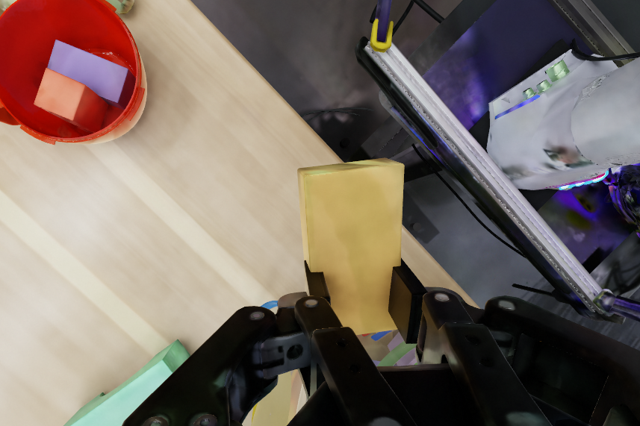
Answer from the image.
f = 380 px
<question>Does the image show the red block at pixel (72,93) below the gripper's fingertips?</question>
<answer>No.</answer>
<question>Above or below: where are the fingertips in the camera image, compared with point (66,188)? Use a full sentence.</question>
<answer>In the camera image, the fingertips are below point (66,188).</answer>
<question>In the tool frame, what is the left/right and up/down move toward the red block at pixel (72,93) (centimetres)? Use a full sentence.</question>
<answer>To center the red block at pixel (72,93) on the tool axis, the gripper moves 22.3 centimetres left and 8.0 centimetres up.</answer>
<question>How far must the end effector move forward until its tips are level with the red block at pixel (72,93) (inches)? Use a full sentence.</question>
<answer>The forward distance from the fingertips along the gripper's pointing direction to the red block at pixel (72,93) is 9.5 inches.</answer>
